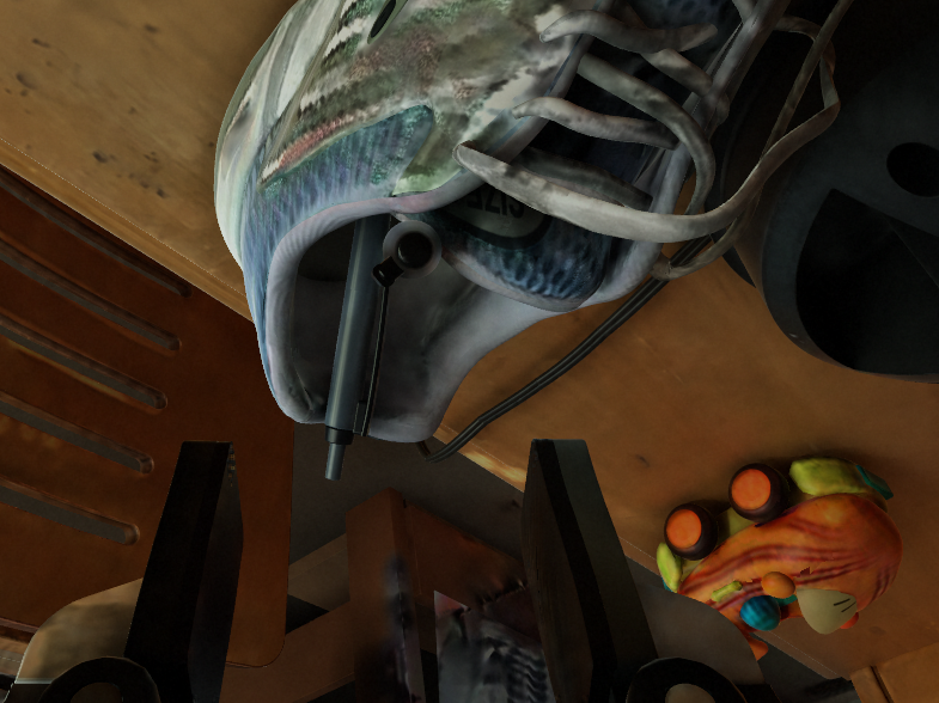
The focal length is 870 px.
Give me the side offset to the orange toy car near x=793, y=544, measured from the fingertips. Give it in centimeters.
The off-center distance of the orange toy car near x=793, y=544 from the gripper centerline is 20.1 cm to the right.
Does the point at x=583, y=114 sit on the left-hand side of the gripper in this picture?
No
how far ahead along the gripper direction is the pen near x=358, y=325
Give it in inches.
Along the tool axis, the pen near x=358, y=325 sits beyond the tool tip by 3.5 in.
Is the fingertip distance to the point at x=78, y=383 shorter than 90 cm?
Yes
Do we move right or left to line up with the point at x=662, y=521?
In the photo, the point at x=662, y=521 is found to the right of the gripper.
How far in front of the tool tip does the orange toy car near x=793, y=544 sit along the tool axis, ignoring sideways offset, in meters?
The orange toy car near x=793, y=544 lies ahead of the gripper tips, along the gripper axis, by 0.193 m.
